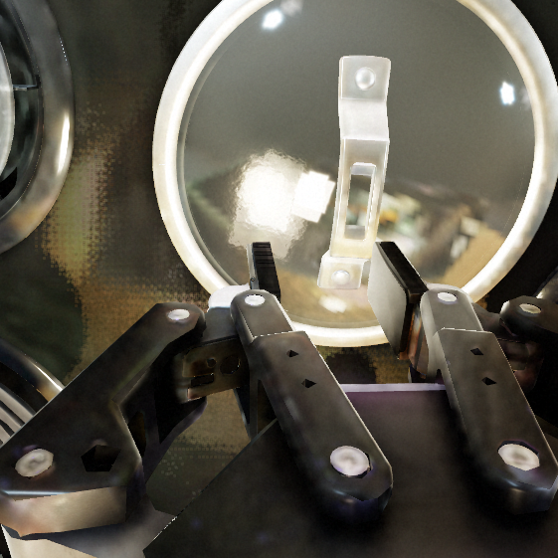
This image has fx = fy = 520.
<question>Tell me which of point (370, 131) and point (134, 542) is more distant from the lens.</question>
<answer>point (370, 131)</answer>
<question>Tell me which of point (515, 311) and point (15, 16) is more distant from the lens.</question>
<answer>point (15, 16)</answer>
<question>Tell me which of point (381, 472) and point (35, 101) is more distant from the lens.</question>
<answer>point (35, 101)</answer>
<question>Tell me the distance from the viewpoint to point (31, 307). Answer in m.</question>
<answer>0.279</answer>
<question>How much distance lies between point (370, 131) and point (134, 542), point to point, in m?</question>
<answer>0.157</answer>
